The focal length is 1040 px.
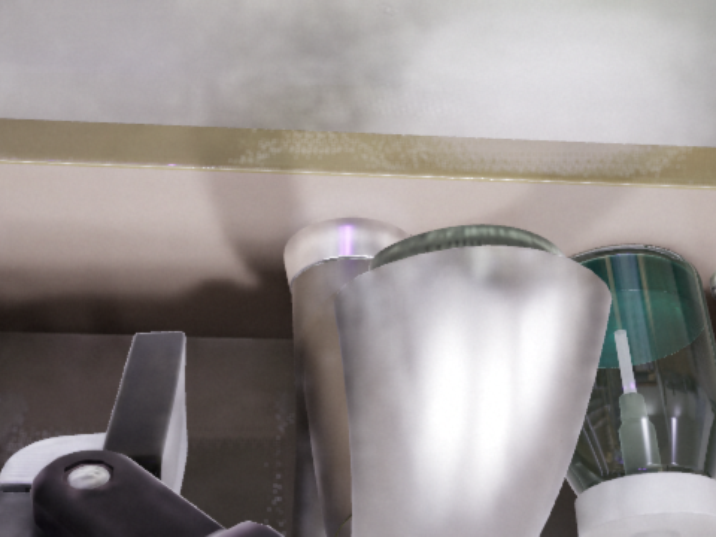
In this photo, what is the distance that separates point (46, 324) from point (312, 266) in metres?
0.150

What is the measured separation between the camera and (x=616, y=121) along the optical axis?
436mm

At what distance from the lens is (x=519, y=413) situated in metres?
0.174

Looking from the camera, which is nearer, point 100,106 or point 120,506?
point 120,506

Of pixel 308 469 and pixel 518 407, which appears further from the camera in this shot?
pixel 308 469

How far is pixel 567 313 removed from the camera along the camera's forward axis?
0.572 ft

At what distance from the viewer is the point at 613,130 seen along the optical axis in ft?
1.421

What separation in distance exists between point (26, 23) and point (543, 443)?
33.4 cm

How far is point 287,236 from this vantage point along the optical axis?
0.428m

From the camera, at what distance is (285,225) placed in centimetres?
42.1

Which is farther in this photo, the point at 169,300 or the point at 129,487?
the point at 169,300

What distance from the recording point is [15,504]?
115mm

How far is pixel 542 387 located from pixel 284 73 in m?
0.284

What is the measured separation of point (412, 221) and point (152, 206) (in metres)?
0.104

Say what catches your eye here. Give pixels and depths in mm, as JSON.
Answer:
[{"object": "cylinder", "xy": [322, 246], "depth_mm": 414}]

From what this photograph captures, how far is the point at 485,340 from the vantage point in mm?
170

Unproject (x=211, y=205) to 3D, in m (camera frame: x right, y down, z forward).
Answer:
(-0.058, -0.025, 0.408)

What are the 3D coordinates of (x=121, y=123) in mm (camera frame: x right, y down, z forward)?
(-90, -55, 395)
